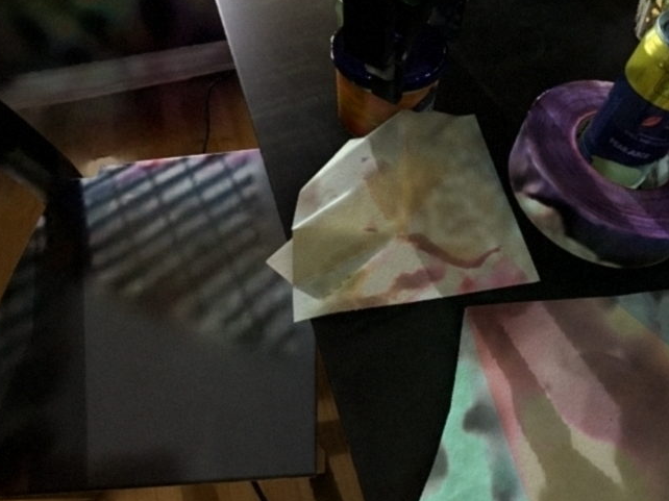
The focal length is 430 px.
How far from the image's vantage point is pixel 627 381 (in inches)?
9.99

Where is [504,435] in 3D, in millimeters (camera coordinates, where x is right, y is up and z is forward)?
(100, -102, 250)

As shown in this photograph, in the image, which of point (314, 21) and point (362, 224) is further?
point (314, 21)

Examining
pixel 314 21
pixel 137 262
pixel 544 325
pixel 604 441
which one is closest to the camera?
pixel 604 441

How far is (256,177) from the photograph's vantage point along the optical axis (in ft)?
2.279

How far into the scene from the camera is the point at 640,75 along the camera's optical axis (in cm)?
21.0

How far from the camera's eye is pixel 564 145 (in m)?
0.280

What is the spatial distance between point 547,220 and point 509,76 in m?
0.179

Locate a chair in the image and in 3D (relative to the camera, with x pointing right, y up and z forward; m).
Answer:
(150, 303), at (-0.219, -0.055, 0.621)

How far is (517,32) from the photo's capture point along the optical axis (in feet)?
1.339

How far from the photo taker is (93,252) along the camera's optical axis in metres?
0.658

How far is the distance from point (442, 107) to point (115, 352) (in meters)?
0.482

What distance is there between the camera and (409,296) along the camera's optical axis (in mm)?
287

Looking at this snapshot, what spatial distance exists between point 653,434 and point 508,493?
0.313 feet

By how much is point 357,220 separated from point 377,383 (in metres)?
0.101

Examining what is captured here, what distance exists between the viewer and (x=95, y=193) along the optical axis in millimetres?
699

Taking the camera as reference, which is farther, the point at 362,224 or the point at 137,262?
the point at 137,262

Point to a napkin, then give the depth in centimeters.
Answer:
(370, 222), 29.4 centimeters

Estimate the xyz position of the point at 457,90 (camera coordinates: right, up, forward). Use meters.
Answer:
(0.120, 0.155, 0.372)
